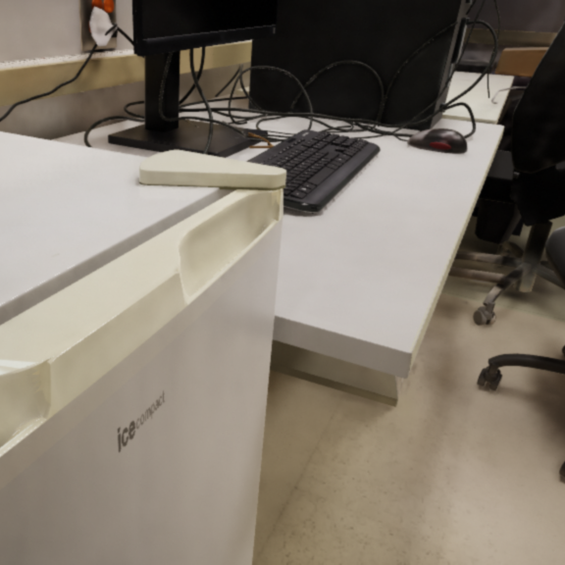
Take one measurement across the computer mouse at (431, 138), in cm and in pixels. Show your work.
True span: about 10.5 cm
Edge pixels: (412, 136), (466, 143)
Span in the image = sqrt((466 - 412)^2 + (143 - 136)^2) = 54 px
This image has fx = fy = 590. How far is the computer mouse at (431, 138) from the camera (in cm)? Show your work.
Depth = focal length * true span / span in the image = 590 * 10.5 / 54 = 114.7 cm
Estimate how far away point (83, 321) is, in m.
0.261
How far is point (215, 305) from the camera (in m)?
0.365
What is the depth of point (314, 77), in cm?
142.0
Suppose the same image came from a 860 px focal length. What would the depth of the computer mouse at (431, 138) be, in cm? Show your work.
Depth = focal length * true span / span in the image = 860 * 10.5 / 54 = 167.2 cm
